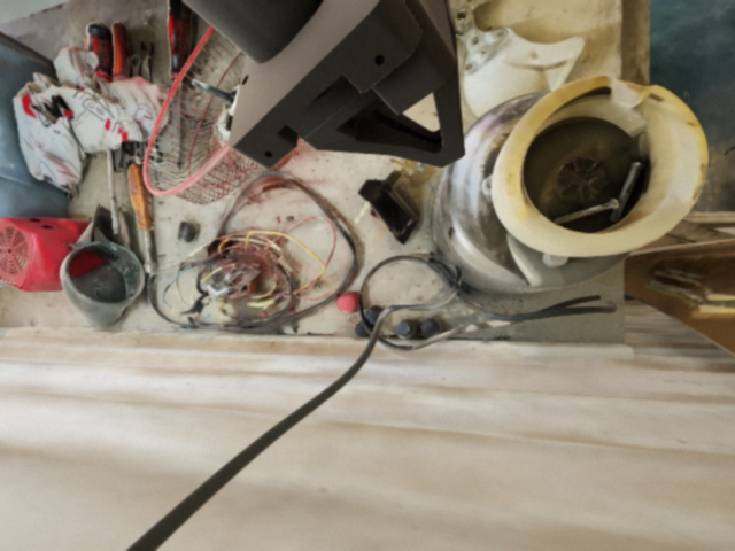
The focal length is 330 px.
What is the depth value of pixel 319,317? Measure in centimeters. Number only. Answer: 43.1
What's the depth of the red wire fan guard at 227,115 in this frame? Measure in centimeters. Number only. Answer: 40.8
Looking at this photo, what's the depth of the orange handled nut driver at 139,201? Measure in centimeters. Number only. Answer: 47.7
